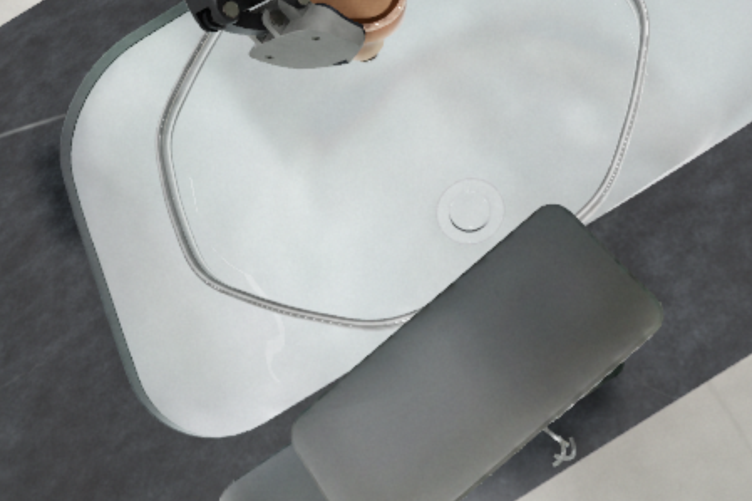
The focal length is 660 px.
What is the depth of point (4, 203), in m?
0.456
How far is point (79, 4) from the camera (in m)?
0.512
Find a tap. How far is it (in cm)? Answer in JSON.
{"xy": [521, 324], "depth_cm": 17.4}
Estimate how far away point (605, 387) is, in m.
0.331
